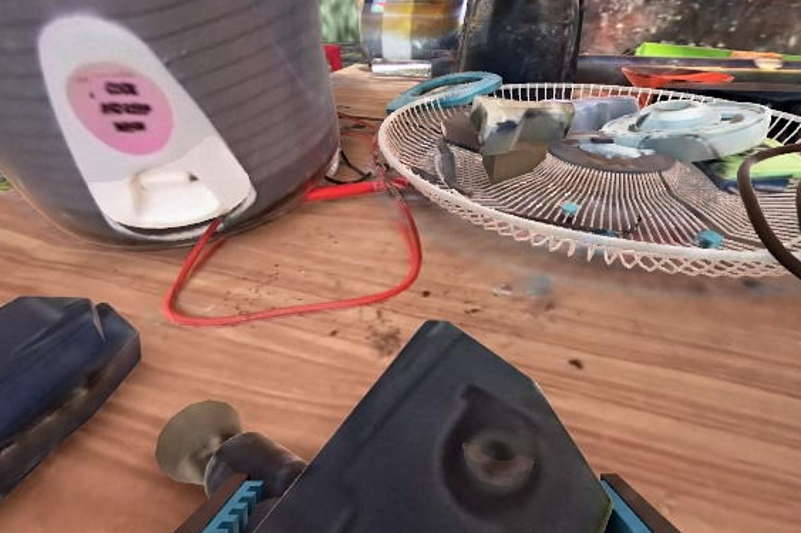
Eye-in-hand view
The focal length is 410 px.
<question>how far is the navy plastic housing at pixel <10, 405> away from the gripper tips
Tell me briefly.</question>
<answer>It's 124mm.</answer>
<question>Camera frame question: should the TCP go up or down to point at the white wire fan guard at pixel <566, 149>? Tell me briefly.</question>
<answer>That's a move up.</answer>
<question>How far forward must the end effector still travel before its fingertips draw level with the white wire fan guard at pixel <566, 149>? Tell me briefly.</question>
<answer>211mm along the approach axis.</answer>
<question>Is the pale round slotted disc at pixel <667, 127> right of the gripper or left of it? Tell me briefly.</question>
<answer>The answer is right.</answer>
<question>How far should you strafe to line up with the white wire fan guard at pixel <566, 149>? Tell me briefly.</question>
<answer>Looks like 107mm right.</answer>
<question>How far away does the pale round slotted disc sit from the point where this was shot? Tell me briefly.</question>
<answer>310mm.</answer>
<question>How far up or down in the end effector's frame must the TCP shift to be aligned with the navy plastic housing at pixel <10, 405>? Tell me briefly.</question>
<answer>The gripper should go 14mm up.</answer>
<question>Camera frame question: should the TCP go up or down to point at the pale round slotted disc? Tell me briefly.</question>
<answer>Direction: up.</answer>
